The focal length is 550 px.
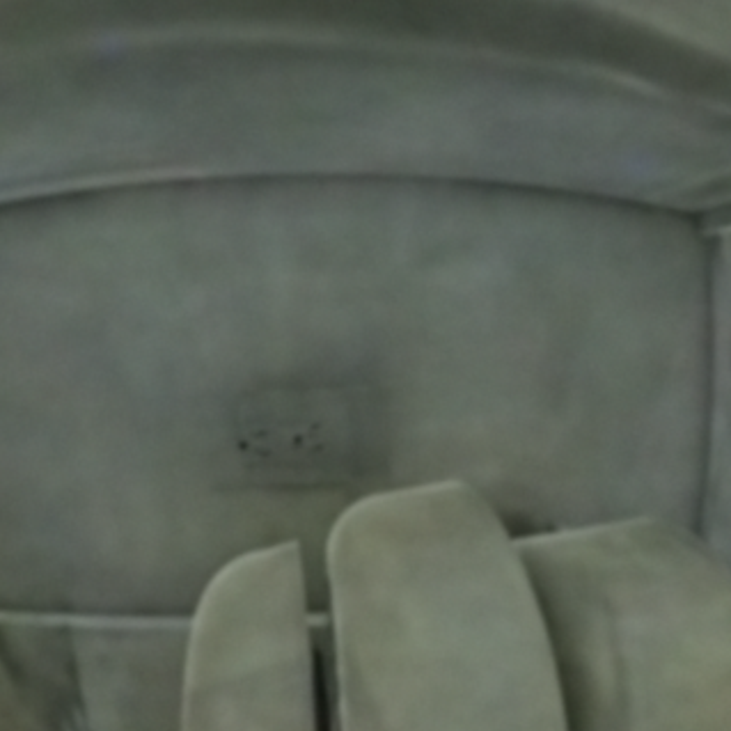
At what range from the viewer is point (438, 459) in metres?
0.442

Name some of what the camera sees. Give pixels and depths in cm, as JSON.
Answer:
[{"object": "cream pan", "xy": [260, 684], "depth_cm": 19.0}]

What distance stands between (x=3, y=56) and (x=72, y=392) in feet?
0.896

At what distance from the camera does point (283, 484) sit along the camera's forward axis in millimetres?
417

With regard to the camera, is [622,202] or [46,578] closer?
[46,578]

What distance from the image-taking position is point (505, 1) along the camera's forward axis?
0.189 metres

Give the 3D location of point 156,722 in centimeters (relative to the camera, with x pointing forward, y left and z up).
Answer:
(37.9, 16.7, -30.9)

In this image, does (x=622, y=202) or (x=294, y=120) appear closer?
(x=294, y=120)

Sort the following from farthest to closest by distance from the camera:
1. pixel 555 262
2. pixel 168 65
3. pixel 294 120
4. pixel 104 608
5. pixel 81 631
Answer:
pixel 555 262 → pixel 104 608 → pixel 81 631 → pixel 294 120 → pixel 168 65

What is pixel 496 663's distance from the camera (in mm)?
155

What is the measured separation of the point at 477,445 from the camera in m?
0.448

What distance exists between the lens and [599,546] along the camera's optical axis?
0.278 meters

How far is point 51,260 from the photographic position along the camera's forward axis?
1.234 ft

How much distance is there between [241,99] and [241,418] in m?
0.231

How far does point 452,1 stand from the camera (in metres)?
0.191

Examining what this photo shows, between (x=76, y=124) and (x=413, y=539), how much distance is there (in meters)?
0.280

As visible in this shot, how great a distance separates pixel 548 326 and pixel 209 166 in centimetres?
30.0

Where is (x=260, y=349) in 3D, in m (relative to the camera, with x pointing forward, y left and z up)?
(0.411, 0.079, 0.012)
